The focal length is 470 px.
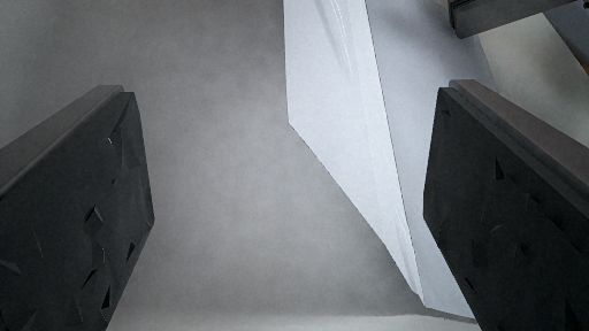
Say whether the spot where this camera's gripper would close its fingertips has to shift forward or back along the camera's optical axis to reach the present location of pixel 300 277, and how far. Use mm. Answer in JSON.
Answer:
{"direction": "forward", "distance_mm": 58}

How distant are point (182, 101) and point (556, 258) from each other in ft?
0.402

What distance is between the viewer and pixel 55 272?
1.82 inches

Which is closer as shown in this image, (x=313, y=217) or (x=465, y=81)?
(x=465, y=81)

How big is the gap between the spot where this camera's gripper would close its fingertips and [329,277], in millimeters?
74

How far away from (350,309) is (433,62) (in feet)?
0.529

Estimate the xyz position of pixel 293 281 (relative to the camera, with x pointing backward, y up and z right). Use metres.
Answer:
(-0.135, -0.033, 0.000)

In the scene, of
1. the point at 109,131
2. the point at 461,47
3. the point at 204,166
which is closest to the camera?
the point at 109,131

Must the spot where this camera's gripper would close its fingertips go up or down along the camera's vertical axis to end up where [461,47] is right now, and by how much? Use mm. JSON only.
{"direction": "up", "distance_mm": 71}

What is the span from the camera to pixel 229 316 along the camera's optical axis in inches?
4.66

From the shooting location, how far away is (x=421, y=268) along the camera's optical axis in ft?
0.530

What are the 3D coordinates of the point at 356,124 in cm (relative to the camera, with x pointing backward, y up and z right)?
(-12.1, 1.0, 1.6)

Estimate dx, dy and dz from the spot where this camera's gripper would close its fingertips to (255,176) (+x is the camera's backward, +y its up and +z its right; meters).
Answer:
(-0.068, -0.005, -0.011)

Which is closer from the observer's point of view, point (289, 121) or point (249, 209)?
point (289, 121)

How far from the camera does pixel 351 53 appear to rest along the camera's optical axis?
14.4cm

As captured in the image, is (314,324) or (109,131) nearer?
(109,131)

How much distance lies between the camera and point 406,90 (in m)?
0.221

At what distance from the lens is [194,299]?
116mm

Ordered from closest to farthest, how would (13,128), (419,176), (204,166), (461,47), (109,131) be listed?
(109,131) → (13,128) → (204,166) → (419,176) → (461,47)

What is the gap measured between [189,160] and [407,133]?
0.104 meters

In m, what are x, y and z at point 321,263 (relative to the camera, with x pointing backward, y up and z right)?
(-0.143, -0.030, 0.008)

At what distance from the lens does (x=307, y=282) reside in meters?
0.137

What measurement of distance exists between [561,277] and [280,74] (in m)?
0.148

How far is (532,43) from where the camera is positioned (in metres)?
0.377

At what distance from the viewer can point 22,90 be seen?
119 mm

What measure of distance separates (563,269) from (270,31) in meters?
0.166

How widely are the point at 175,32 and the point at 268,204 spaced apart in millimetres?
68
